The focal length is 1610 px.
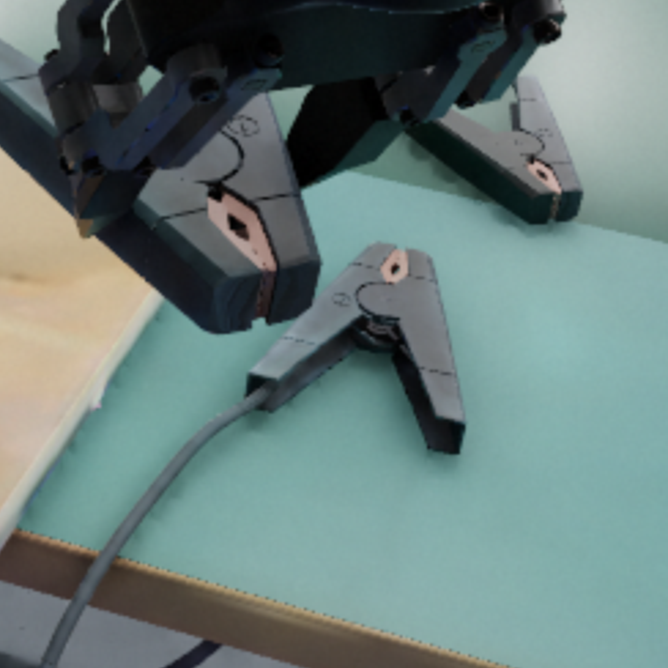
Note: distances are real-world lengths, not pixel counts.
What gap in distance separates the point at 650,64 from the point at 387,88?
24.37 inches

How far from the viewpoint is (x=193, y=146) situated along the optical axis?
0.321 meters

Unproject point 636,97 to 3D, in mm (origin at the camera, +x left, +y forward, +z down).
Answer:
(-170, 919, -134)

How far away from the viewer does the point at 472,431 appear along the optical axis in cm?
66.3

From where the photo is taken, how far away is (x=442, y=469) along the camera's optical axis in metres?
0.642

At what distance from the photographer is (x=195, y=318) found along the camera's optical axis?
376 mm

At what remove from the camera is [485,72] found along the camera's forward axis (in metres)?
0.351

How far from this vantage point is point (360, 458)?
0.640 metres

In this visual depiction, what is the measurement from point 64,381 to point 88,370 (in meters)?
0.012

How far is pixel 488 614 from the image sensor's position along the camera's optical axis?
0.582 m

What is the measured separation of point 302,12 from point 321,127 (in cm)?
9.9

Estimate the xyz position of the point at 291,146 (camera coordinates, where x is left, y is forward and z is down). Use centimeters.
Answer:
(1.1, 41.0, -4.8)

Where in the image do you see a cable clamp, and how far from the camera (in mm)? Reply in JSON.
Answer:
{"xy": [392, 291], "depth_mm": 698}

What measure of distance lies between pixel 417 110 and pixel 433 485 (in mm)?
297

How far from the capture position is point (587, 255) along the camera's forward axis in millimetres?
780
